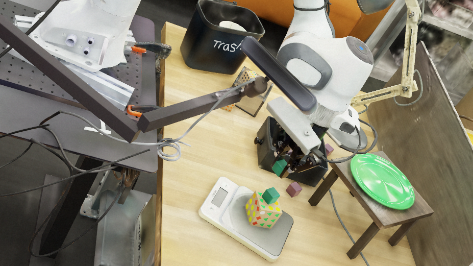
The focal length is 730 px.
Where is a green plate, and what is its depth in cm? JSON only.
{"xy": [400, 194], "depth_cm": 173.5}
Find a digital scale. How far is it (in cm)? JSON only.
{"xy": [233, 222], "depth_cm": 160.1}
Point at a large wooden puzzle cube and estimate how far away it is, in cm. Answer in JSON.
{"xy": [267, 219], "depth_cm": 161.3}
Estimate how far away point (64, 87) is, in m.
1.181
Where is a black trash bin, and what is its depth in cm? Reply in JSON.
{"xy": [223, 57], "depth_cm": 202.0}
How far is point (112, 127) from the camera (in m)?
1.161
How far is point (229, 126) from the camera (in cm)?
190.7
